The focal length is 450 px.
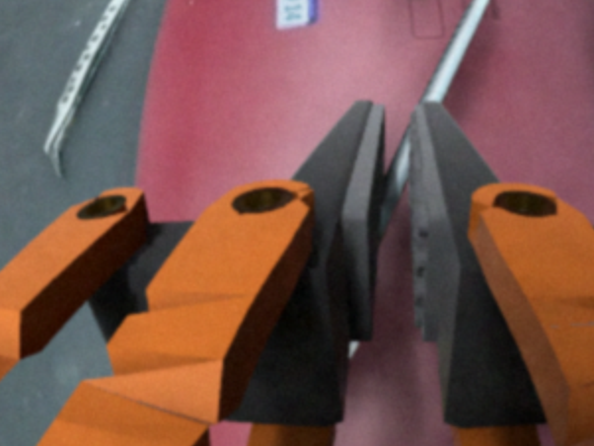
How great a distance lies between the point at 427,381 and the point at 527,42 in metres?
0.12

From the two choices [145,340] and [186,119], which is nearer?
[145,340]

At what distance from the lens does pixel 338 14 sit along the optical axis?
156 millimetres

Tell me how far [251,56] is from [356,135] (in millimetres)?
98

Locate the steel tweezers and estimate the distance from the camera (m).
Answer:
(54, 141), 0.187 m

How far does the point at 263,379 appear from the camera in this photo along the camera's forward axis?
47mm

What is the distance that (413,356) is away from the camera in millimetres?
121

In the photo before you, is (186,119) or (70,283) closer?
(70,283)

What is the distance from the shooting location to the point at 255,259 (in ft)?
0.11

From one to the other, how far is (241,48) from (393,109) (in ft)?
0.21

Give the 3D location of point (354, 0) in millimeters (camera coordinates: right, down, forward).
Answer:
(17, -85, 157)

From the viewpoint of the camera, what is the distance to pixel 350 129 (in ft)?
0.27

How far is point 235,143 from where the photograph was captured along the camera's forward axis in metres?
0.15

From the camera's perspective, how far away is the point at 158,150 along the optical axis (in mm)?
160

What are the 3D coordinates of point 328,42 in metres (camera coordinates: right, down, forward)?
(0.008, -0.065, 0.154)

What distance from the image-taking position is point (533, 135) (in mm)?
128

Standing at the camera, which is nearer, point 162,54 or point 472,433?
point 472,433
